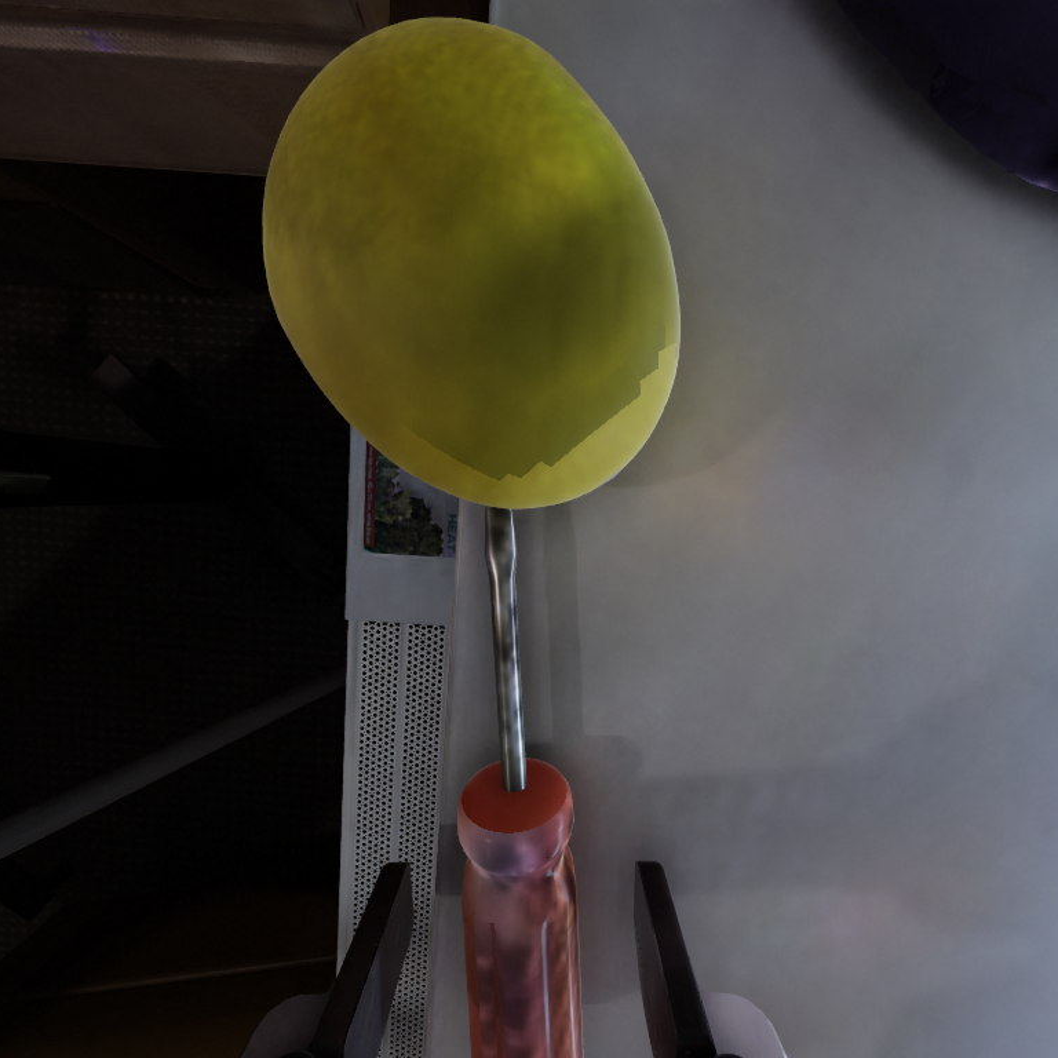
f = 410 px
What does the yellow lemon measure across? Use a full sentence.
The yellow lemon measures 0.056m across.

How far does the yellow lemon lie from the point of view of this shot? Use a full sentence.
The yellow lemon appears at a camera distance of 0.055m.

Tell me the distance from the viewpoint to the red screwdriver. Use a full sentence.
Relative to the camera, the red screwdriver sits at a depth of 0.091m.

